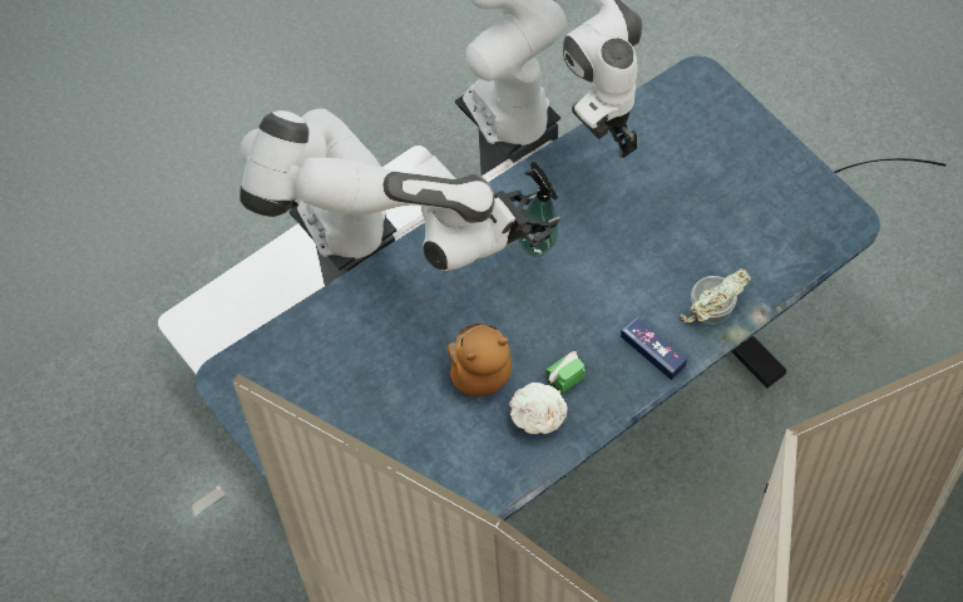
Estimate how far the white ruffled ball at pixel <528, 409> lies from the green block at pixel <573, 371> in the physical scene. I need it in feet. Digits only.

0.5

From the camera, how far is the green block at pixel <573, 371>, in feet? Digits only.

13.3

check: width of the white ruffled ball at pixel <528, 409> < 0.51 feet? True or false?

True.

